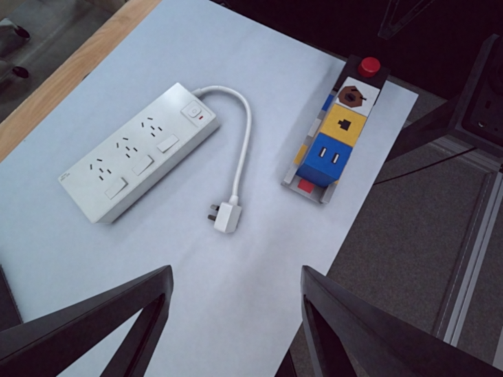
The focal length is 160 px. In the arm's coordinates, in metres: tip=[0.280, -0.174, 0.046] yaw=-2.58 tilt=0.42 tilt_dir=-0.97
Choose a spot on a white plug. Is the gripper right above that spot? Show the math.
White plug: pixel (227, 224)
Where the gripper would land: (247, 242)
Error right in the picture ≈ -0.022 m
Error up in the picture ≈ 0.025 m
Picture right, in the arm's axes = (cos(yaw), sin(yaw)) = (cos(-2.58), sin(-2.58)) = (-0.846, -0.533)
Picture up, in the arm's axes = (-sin(yaw), cos(yaw)) = (0.533, -0.846)
Move = error right × picture right + error up × picture up = -0.022 × (-0.846, -0.533) + 0.025 × (0.533, -0.846) = (0.032, -0.009) m
Target = tip + move = (0.280, -0.174) + (0.032, -0.009) = (0.312, -0.183) m
Distance to move = √(0.032² + (-0.009)²) = 0.033 m
Lined up (within 0.02 m)? 0.033 ≥ 0.02, so no
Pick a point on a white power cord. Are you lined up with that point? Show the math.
White power cord: pixel (244, 99)
Where the gripper would land: (247, 242)
Error right in the picture ≈ -0.005 m
Error up in the picture ≈ 0.210 m
Picture right, in the arm's axes = (cos(yaw), sin(yaw)) = (cos(-2.58), sin(-2.58)) = (-0.846, -0.533)
Picture up, in the arm's axes = (-sin(yaw), cos(yaw)) = (0.533, -0.846)
Move = error right × picture right + error up × picture up = -0.005 × (-0.846, -0.533) + 0.210 × (0.533, -0.846) = (0.116, -0.175) m
Target = tip + move = (0.280, -0.174) + (0.116, -0.175) = (0.396, -0.349) m
Distance to move = √(0.116² + (-0.175)²) = 0.210 m
Lined up (within 0.02 m)? 0.210 ≥ 0.02, so no
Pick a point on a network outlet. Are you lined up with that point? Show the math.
Network outlet: pixel (342, 122)
Where the gripper would land: (247, 242)
Error right in the picture ≈ 0.119 m
Error up in the picture ≈ 0.146 m
Picture right, in the arm's axes = (cos(yaw), sin(yaw)) = (cos(-2.58), sin(-2.58)) = (-0.846, -0.533)
Picture up, in the arm's axes = (-sin(yaw), cos(yaw)) = (0.533, -0.846)
Move = error right × picture right + error up × picture up = 0.119 × (-0.846, -0.533) + 0.146 × (0.533, -0.846) = (-0.023, -0.187) m
Target = tip + move = (0.280, -0.174) + (-0.023, -0.187) = (0.257, -0.361) m
Distance to move = √((-0.023)² + (-0.187)²) = 0.188 m
Lined up (within 0.02 m)? 0.188 ≥ 0.02, so no
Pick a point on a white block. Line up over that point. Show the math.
White block: pixel (359, 101)
Where the gripper would land: (247, 242)
Error right in the picture ≈ 0.144 m
Error up in the picture ≈ 0.176 m
Picture right, in the arm's axes = (cos(yaw), sin(yaw)) = (cos(-2.58), sin(-2.58)) = (-0.846, -0.533)
Picture up, in the arm's axes = (-sin(yaw), cos(yaw)) = (0.533, -0.846)
Move = error right × picture right + error up × picture up = 0.144 × (-0.846, -0.533) + 0.176 × (0.533, -0.846) = (-0.028, -0.226) m
Target = tip + move = (0.280, -0.174) + (-0.028, -0.226) = (0.252, -0.400) m
Distance to move = √((-0.028)² + (-0.226)²) = 0.228 m
Lined up before moving (within 0.02 m)? 0.228 ≥ 0.02, so no
